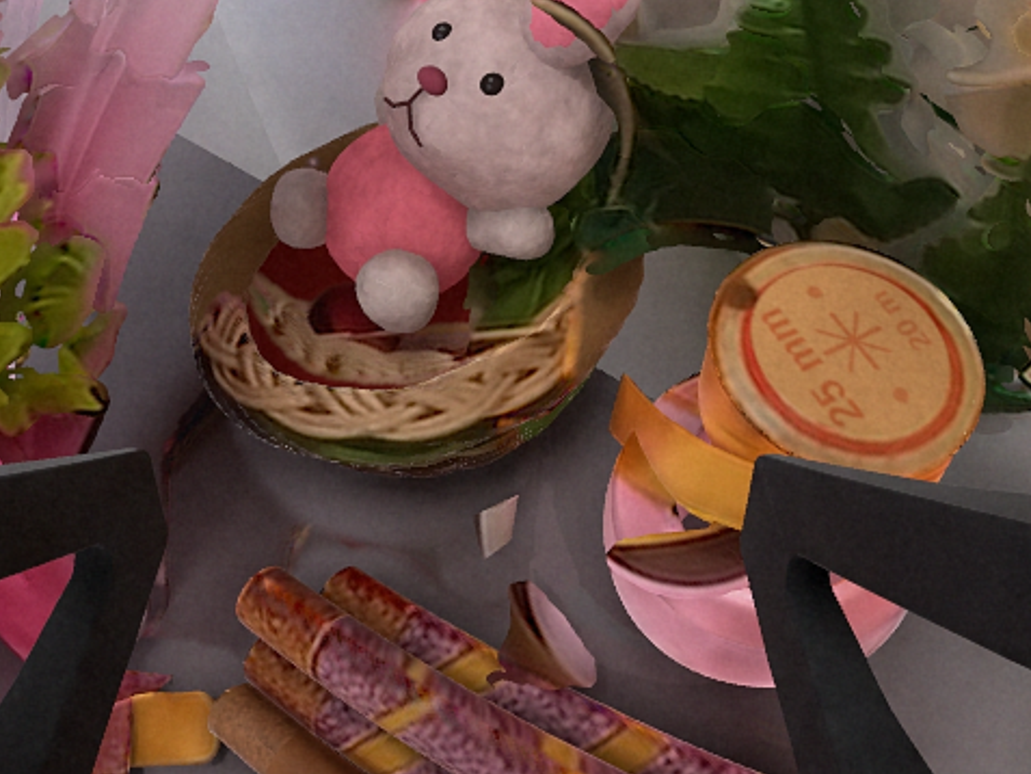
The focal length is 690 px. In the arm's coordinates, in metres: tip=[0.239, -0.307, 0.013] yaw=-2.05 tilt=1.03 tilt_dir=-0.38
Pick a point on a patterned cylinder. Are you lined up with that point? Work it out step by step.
Patterned cylinder: pixel (463, 725)
Going straight down, the gripper lands at: (529, 659)
Error right in the image ≈ -0.013 m
Error up in the image ≈ -0.017 m
Image right, in the arm's axes = (cos(yaw), sin(yaw)) = (cos(-2.05), sin(-2.05)) = (-0.461, -0.887)
Image up, in the arm's axes = (-sin(yaw), cos(yaw)) = (0.887, -0.461)
Move = error right × image right + error up × image up = -0.013 × (-0.461, -0.887) + (-0.017) × (0.887, -0.461) = (-0.009, 0.019) m
Target = tip + move = (0.239, -0.307) + (-0.009, 0.019) = (0.230, -0.288) m
Distance to move = √((-0.009)² + 0.019²) = 0.021 m
Lined up (within 0.02 m)? 0.021 ≥ 0.02, so no
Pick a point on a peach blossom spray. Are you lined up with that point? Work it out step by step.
Peach blossom spray: pixel (684, 156)
Going straight down, the gripper lands at: (529, 659)
Error right in the image ≈ 0.056 m
Error up in the image ≈ 0.125 m
Image right, in the arm's axes = (cos(yaw), sin(yaw)) = (cos(-2.05), sin(-2.05)) = (-0.461, -0.887)
Image up, in the arm's axes = (-sin(yaw), cos(yaw)) = (0.887, -0.461)
Move = error right × image right + error up × image up = 0.056 × (-0.461, -0.887) + 0.125 × (0.887, -0.461) = (0.085, -0.107) m
Target = tip + move = (0.239, -0.307) + (0.085, -0.107) = (0.324, -0.414) m
Distance to move = √(0.085² + (-0.107)²) = 0.137 m
Lined up (within 0.02 m)? 0.137 ≥ 0.02, so no
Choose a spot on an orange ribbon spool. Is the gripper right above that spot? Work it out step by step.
Orange ribbon spool: pixel (902, 362)
Going straight down, the gripper lands at: (529, 659)
Error right in the image ≈ 0.085 m
Error up in the image ≈ 0.038 m
Image right, in the arm's axes = (cos(yaw), sin(yaw)) = (cos(-2.05), sin(-2.05)) = (-0.461, -0.887)
Image up, in the arm's axes = (-sin(yaw), cos(yaw)) = (0.887, -0.461)
Move = error right × image right + error up × image up = 0.085 × (-0.461, -0.887) + 0.038 × (0.887, -0.461) = (-0.005, -0.093) m
Target = tip + move = (0.239, -0.307) + (-0.005, -0.093) = (0.234, -0.400) m
Distance to move = √((-0.005)² + (-0.093)²) = 0.093 m
Lined up (within 0.02 m)? 0.093 ≥ 0.02, so no
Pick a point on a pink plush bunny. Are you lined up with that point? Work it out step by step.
Pink plush bunny: pixel (450, 163)
Going straight down, the gripper lands at: (529, 659)
Error right in the image ≈ -0.008 m
Error up in the image ≈ 0.104 m
Image right, in the arm's axes = (cos(yaw), sin(yaw)) = (cos(-2.05), sin(-2.05)) = (-0.461, -0.887)
Image up, in the arm's axes = (-sin(yaw), cos(yaw)) = (0.887, -0.461)
Move = error right × image right + error up × image up = -0.008 × (-0.461, -0.887) + 0.104 × (0.887, -0.461) = (0.096, -0.041) m
Target = tip + move = (0.239, -0.307) + (0.096, -0.041) = (0.335, -0.348) m
Distance to move = √(0.096² + (-0.041)²) = 0.104 m
Lined up (within 0.02 m)? 0.104 ≥ 0.02, so no
